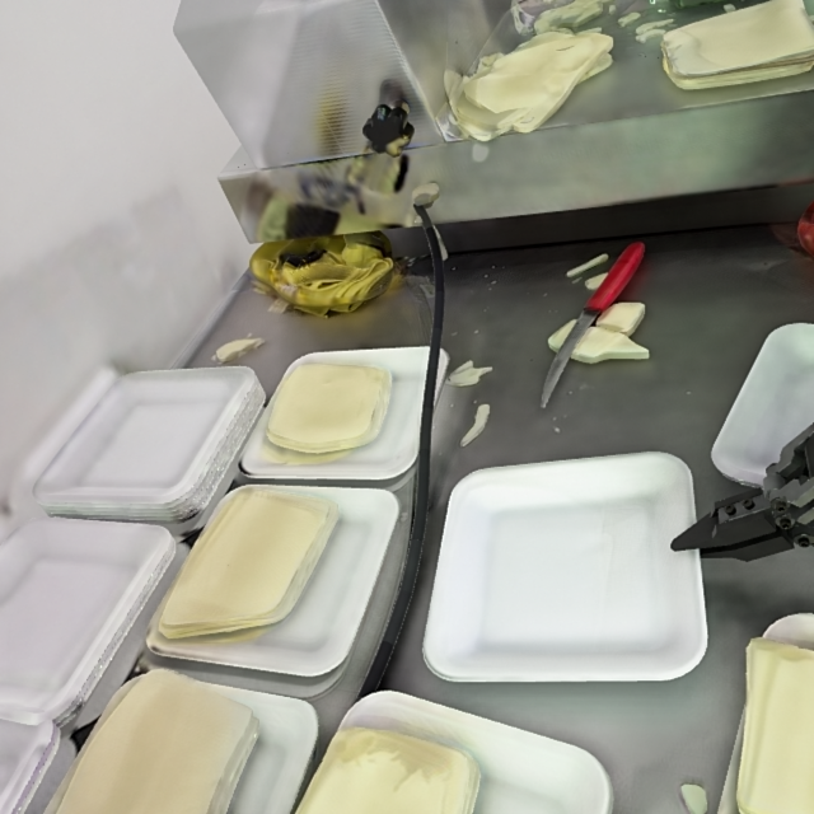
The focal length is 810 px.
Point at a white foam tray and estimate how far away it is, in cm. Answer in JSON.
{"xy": [583, 580], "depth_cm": 47.1}
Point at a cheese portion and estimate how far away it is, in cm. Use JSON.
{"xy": [257, 534], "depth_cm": 55.0}
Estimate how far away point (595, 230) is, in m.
0.763
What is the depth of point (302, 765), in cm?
42.3
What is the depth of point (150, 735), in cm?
45.3
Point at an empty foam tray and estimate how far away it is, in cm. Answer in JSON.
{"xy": [164, 410], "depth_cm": 68.9}
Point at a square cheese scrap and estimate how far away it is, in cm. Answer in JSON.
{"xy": [634, 314], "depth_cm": 64.1}
